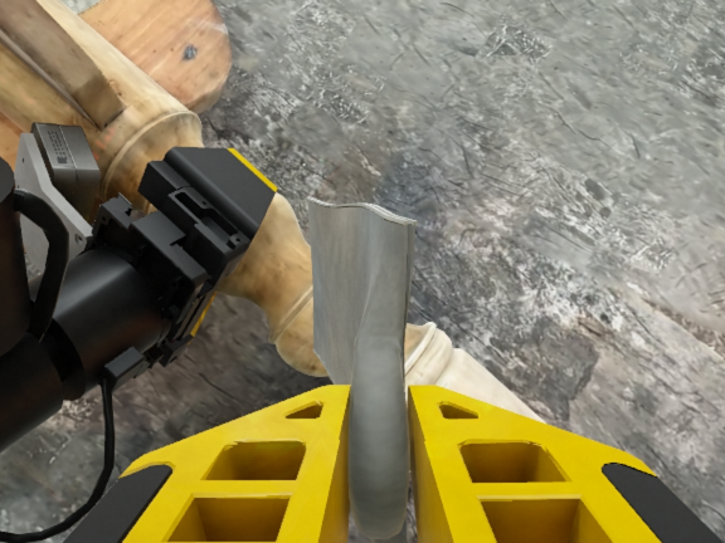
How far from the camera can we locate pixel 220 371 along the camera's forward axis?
0.418 meters

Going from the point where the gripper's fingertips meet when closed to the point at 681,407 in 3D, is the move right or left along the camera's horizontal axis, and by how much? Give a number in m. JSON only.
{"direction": "right", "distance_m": 0.229}

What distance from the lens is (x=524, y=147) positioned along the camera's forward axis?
0.460 m

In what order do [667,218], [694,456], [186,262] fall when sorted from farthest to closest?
[667,218] → [694,456] → [186,262]

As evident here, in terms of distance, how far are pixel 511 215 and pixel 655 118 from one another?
0.497 feet

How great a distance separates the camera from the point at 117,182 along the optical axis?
1.054ft

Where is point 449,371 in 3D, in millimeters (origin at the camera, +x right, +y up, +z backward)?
(50, -58, -318)

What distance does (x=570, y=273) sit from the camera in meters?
0.431

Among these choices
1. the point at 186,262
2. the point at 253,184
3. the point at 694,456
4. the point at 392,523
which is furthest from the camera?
the point at 694,456

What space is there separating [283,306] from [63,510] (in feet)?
0.789

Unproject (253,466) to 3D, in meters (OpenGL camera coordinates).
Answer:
(-0.015, -0.027, -0.077)

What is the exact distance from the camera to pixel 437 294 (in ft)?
1.409

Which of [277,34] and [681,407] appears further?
[277,34]

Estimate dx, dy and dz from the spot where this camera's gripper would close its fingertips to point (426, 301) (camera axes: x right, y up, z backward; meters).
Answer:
(0.047, 0.001, -0.332)

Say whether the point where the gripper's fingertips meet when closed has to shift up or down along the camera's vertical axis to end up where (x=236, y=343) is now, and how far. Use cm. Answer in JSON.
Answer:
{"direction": "down", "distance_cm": 3.2}

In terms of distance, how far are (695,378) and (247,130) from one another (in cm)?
40.3

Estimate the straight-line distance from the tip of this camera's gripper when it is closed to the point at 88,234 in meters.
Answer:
0.217

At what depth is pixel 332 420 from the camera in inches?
3.11

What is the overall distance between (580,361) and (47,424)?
403 millimetres

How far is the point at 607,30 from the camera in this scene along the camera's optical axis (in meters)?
0.488

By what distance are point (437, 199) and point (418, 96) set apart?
0.097m

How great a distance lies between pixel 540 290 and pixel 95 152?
32.4cm

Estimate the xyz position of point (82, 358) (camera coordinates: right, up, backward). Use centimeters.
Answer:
(-11.8, -3.7, -23.1)

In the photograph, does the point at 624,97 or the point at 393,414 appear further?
the point at 624,97

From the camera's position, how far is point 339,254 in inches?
7.05

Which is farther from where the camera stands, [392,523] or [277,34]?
[277,34]

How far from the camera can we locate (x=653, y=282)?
428 millimetres
